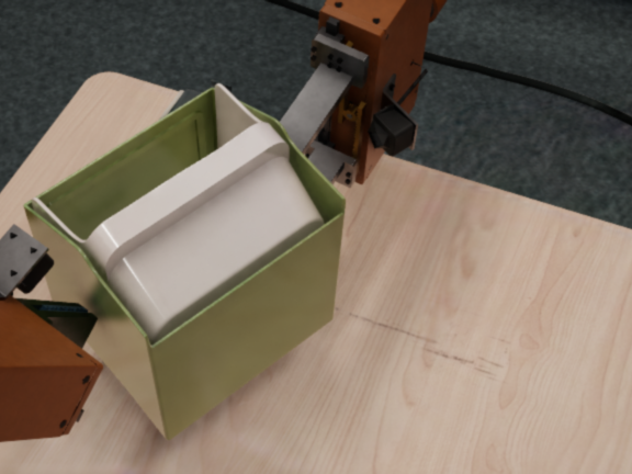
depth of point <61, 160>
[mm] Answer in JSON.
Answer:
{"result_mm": 1052}
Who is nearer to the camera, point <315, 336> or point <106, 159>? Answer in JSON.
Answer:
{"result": "point <106, 159>"}
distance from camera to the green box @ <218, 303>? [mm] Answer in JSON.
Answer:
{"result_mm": 763}
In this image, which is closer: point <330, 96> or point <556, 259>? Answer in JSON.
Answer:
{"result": "point <330, 96>"}
